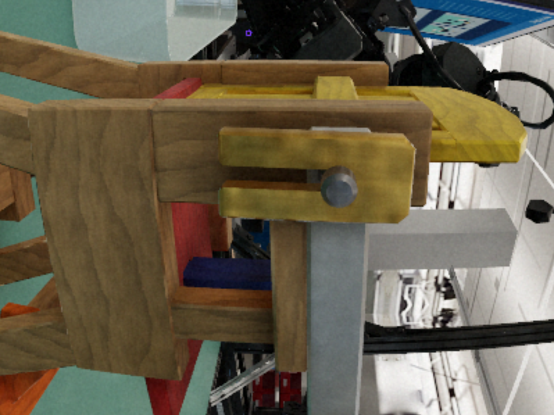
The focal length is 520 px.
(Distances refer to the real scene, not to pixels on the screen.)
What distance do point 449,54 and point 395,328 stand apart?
1.801 feet

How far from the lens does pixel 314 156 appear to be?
0.288 feet

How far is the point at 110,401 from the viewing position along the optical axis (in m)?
0.38

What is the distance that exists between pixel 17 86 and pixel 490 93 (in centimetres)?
32.2

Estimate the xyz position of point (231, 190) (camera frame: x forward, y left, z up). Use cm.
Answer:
(9.2, 0.8, 0.3)

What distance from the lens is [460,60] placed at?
34.9cm

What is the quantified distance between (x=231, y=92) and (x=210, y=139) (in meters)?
0.07

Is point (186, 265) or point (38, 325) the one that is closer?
point (38, 325)

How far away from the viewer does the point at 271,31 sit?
13.46 inches

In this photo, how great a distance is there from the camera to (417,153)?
98 mm

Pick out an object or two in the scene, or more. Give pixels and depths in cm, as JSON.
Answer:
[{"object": "tray", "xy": [332, 378], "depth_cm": 11.3}]

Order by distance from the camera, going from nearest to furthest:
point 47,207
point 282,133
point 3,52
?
point 282,133, point 47,207, point 3,52

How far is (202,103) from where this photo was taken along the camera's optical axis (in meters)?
0.10

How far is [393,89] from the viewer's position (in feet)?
0.52

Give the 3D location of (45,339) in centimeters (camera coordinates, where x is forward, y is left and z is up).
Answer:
(12.6, 6.1, -3.5)

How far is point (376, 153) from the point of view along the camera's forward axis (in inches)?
3.42

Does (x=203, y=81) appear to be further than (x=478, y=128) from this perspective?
Yes
